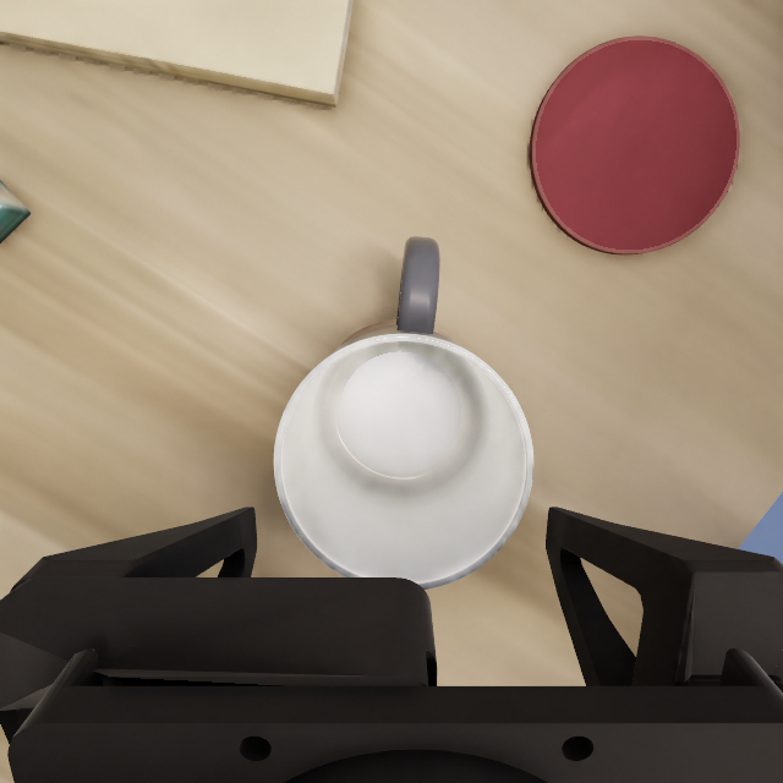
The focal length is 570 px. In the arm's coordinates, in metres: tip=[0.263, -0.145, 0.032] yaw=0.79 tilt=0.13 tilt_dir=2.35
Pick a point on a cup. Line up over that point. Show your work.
Cup: at (416, 482)
Going straight down, the gripper lands at: (397, 452)
Gap right in the picture ≈ 0.009 m
Gap up in the picture ≈ -0.013 m
Picture right, in the arm's axes = (cos(yaw), sin(yaw)) = (cos(0.79), sin(0.79)) = (0.704, 0.710)
Picture up, in the arm's axes = (-sin(yaw), cos(yaw)) = (-0.710, 0.704)
Move = gap right · picture right + gap up · picture up = 0.009 · (0.704, 0.710) + (-0.013) · (-0.710, 0.704) = (0.016, -0.003) m
Goal = tip + move = (0.263, -0.145) + (0.016, -0.003) = (0.279, -0.148) m
Distance to move = √(0.016² + (-0.003)²) = 0.016 m
Lined up already (within 0.02 m)? 0.016 < 0.02, so yes
